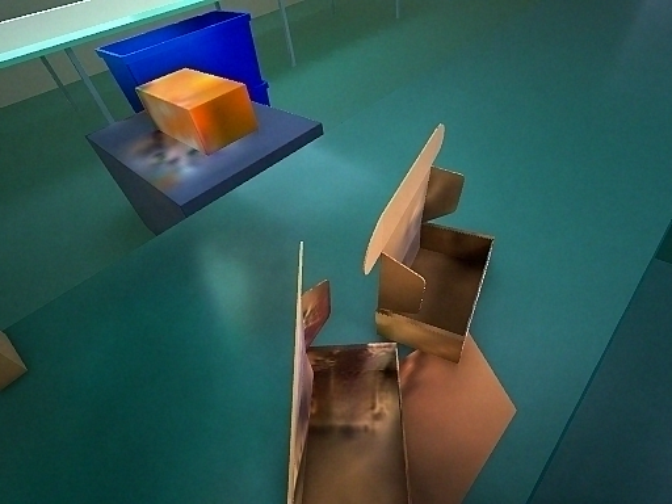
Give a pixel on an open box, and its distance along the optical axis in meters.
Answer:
(327, 415), 0.419 meters

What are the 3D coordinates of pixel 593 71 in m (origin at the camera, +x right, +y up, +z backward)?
(0.720, 0.504, -0.983)

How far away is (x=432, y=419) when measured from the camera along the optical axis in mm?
403

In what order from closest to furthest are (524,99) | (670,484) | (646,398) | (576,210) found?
(670,484)
(646,398)
(576,210)
(524,99)

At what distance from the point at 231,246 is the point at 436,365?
41.9 cm

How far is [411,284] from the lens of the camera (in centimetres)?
38.7

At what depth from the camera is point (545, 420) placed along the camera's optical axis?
387mm

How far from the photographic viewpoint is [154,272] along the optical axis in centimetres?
64.0

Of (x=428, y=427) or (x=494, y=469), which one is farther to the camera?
(x=428, y=427)

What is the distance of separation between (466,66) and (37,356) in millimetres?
1303

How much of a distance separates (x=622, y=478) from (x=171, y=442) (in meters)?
0.484

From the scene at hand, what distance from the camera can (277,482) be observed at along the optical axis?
37.9 centimetres

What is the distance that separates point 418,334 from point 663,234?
0.440 metres

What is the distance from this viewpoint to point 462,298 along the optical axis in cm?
51.1

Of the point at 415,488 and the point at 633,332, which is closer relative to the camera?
the point at 415,488

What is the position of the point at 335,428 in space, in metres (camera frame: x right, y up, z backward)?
(-0.001, -0.204, -0.407)

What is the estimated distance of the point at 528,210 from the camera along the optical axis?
62.5cm

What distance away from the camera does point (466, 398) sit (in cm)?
41.4
